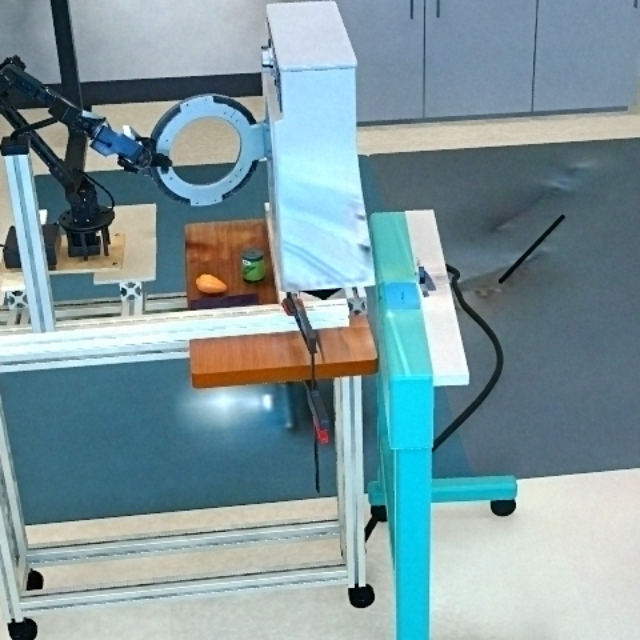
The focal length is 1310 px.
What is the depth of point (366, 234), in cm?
238.8
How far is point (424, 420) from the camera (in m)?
2.207
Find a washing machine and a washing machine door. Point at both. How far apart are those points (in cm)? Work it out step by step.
Washing machine: at (304, 242), depth ≈ 237.9 cm
Washing machine door: at (188, 134), depth ≈ 252.8 cm
Gap across the image ≈ 31.8 cm
Depth gap = 252.8 - 237.9 = 14.9 cm
Distance = √(gap across the image² + depth gap²) = √(31.8² + 14.9²) = 35.1 cm
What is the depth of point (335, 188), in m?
2.335
